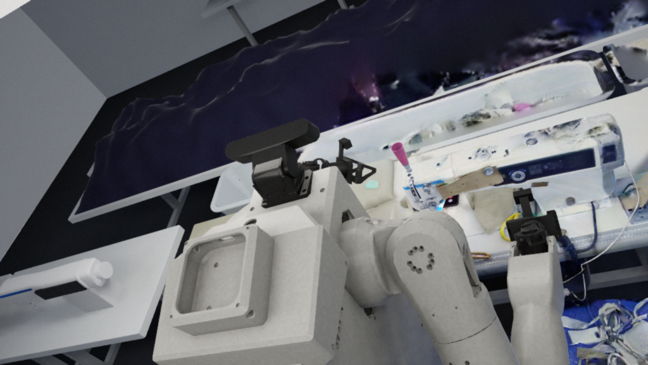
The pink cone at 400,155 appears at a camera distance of 1.5 m.
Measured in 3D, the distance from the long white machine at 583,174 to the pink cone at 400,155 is 0.5 m.
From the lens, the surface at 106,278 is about 2.1 m away.
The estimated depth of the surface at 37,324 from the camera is 2.4 m.
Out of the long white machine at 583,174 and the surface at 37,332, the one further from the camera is the surface at 37,332.
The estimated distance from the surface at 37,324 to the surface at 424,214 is 2.3 m.
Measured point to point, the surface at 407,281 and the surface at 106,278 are 1.7 m apart.
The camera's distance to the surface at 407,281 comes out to 0.8 m.
